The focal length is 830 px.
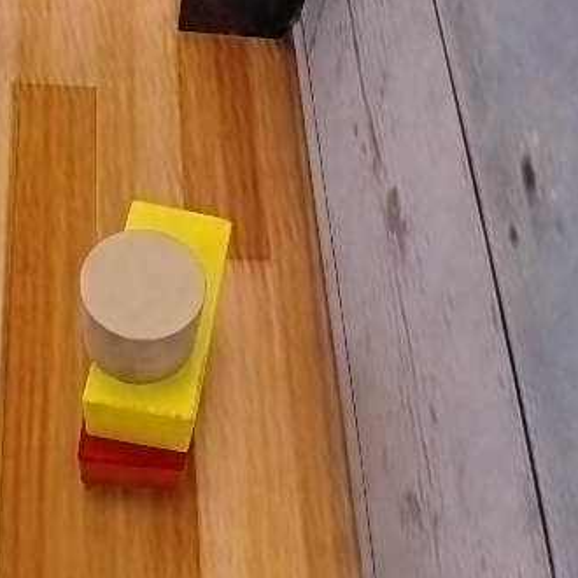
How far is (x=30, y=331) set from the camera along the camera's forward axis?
27.1 cm

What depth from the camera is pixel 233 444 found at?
267 mm

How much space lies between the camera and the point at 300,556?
255mm

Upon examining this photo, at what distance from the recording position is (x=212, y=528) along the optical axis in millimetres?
254

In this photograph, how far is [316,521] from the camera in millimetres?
261

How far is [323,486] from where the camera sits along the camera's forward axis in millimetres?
266

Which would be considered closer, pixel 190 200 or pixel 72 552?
pixel 72 552

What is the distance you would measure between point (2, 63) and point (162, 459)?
0.564ft

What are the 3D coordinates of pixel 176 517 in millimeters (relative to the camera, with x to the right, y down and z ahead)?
(-35, 70, 253)

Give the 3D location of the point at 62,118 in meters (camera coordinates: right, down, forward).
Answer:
(-0.083, -0.062, 0.310)

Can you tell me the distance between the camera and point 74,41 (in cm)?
32.7

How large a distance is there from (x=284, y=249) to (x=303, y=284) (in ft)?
0.050

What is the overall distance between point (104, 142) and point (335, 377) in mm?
121

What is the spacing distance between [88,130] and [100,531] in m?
0.146

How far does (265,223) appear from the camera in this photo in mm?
306

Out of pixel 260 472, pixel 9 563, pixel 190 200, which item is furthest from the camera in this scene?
pixel 190 200

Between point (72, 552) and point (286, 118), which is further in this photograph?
point (286, 118)
